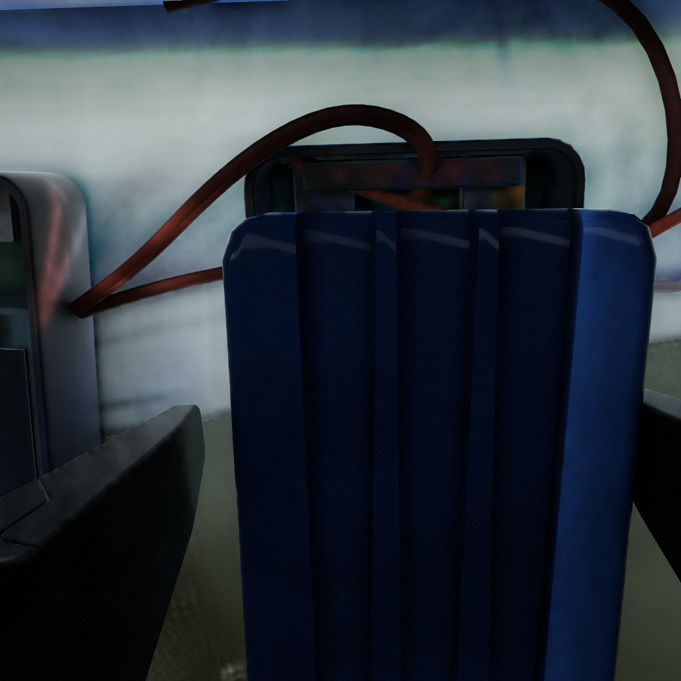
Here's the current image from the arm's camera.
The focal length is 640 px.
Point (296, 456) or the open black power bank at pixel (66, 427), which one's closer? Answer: Point (296, 456)
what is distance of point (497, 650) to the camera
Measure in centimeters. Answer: 11.2 centimeters
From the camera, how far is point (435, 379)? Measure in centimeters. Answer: 10.1 centimeters
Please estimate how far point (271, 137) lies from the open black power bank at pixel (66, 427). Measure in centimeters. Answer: 8.3 centimeters
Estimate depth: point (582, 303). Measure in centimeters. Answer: 9.4 centimeters
